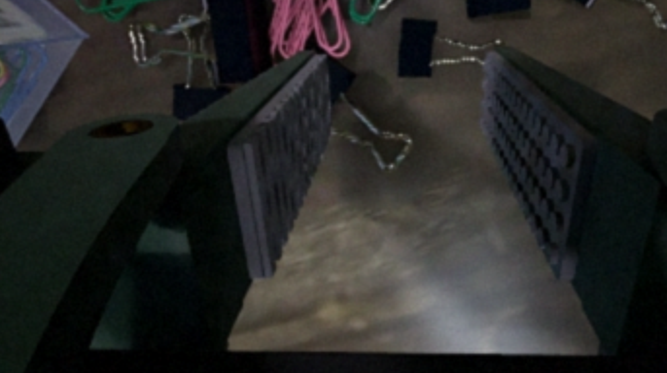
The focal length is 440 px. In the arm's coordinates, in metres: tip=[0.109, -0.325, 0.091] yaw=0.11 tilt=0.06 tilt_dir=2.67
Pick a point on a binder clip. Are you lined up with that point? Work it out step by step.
Binder clip: pixel (409, 45)
Spot straight below the gripper: (409, 70)
Offset right in the picture ≈ 0.000 m
Offset up in the picture ≈ 0.008 m
Picture right, in the arm's axes = (cos(yaw), sin(yaw)) = (cos(0.11), sin(0.11)) = (0.994, 0.110)
Picture up, in the arm's axes = (-sin(yaw), cos(yaw)) = (-0.110, 0.994)
Move = offset right * picture right + offset up * picture up = 0.000 * (0.994, 0.110) + 0.008 * (-0.110, 0.994) = (-0.001, 0.008) m
Target = tip + move = (0.109, -0.325) + (-0.001, 0.008) = (0.108, -0.317) m
Length of the move = sqrt((-0.001)^2 + 0.008^2) = 0.008 m
Lined up (within 0.02 m)? 0.008 < 0.02, so yes
